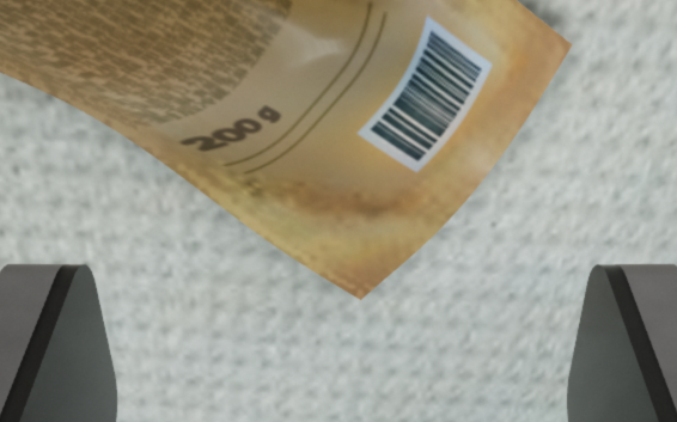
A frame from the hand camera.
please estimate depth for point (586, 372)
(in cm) approx. 9.0 cm
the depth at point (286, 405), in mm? approx. 318 mm
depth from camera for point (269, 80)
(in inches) approx. 8.5 in
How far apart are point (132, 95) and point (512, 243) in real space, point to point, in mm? approx. 115 mm
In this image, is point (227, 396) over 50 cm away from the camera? no
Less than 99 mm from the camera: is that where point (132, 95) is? no
